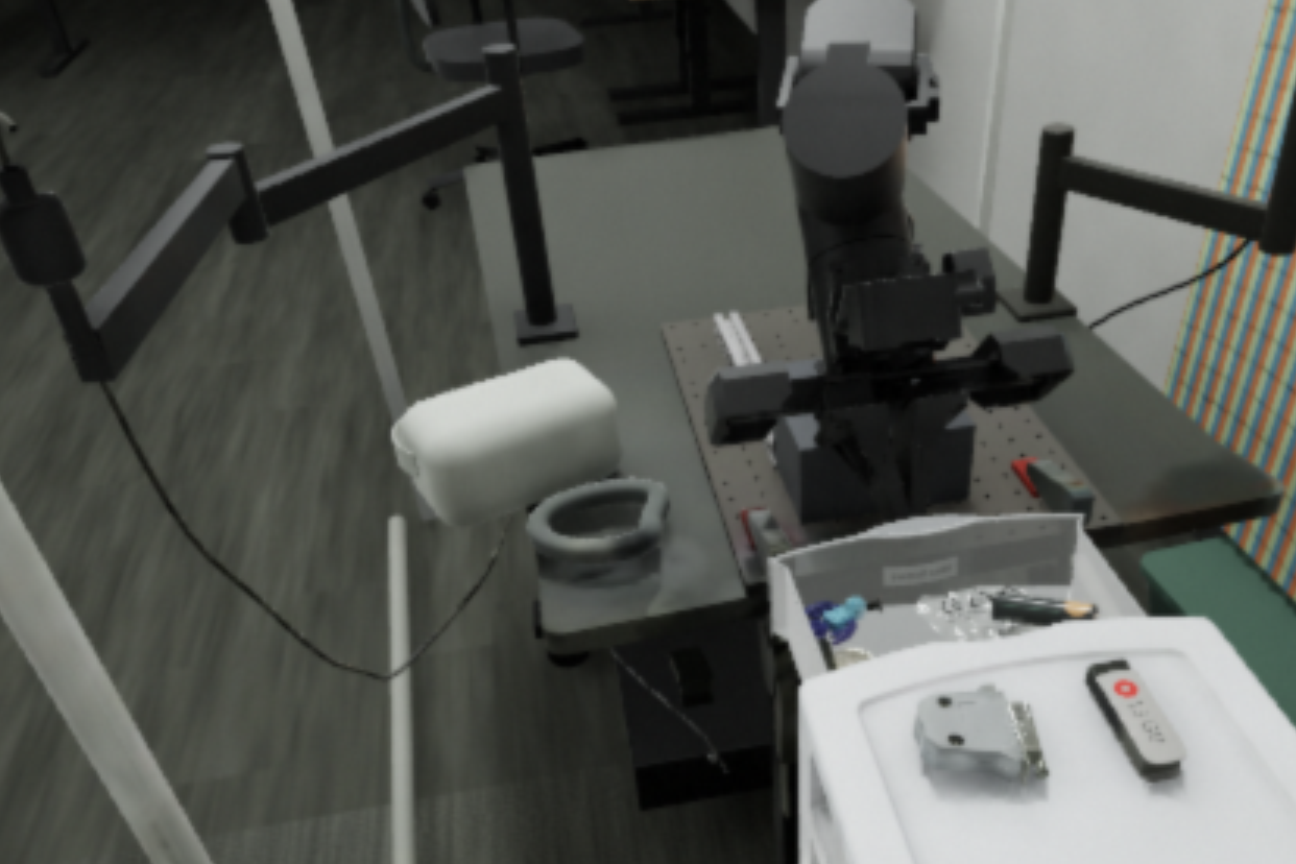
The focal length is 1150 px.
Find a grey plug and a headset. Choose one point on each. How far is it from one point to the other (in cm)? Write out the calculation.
Grey plug: pixel (987, 724), depth ≈ 42.7 cm
Headset: pixel (477, 427), depth ≈ 91.7 cm
Gap across the image ≈ 34.1 cm
Depth gap = 91.7 - 42.7 = 49.0 cm
Distance = sqrt(gap across the image^2 + depth gap^2) = sqrt(34.1^2 + 49.0^2) = 59.7 cm
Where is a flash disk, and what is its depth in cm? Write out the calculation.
Pixel: (1137, 734)
Edges: (1103, 664), (1172, 779)
Span in pixels = sqrt((1172 - 1103)^2 + (779 - 664)^2) = 134 px
Real span ≈ 5.3 cm
Distance = focal length * real span / span in pixels = 1150 * 5.3 / 134 = 45.5 cm
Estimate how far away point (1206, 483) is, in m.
0.964
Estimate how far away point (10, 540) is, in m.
0.640
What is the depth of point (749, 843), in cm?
167.3
